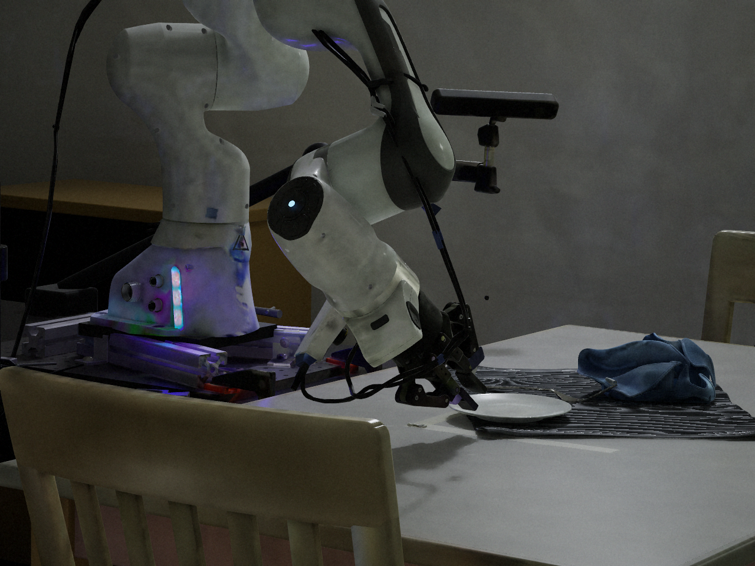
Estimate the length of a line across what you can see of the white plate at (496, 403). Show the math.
Actual size ≈ 13.7 cm
Edge pixels: (451, 407), (571, 407)
Apparent size = 571 - 451 = 120 px
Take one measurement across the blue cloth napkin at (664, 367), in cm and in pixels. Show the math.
Actual size ≈ 16.5 cm
Edge pixels: (578, 364), (714, 369)
Apparent size = √((714 - 578)² + (369 - 364)²) = 136 px
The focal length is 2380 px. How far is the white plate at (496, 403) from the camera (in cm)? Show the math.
Depth = focal length · actual size / apparent size = 2380 · 13.7 / 120 = 271.7 cm
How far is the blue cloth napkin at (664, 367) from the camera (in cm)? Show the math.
Depth = focal length · actual size / apparent size = 2380 · 16.5 / 136 = 288.8 cm
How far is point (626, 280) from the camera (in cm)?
429.4
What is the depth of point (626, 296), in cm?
429.7
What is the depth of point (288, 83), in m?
2.985
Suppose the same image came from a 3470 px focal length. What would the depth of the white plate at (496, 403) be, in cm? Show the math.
Depth = focal length · actual size / apparent size = 3470 · 13.7 / 120 = 396.2 cm
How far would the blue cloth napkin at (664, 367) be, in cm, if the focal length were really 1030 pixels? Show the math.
Depth = focal length · actual size / apparent size = 1030 · 16.5 / 136 = 125.0 cm
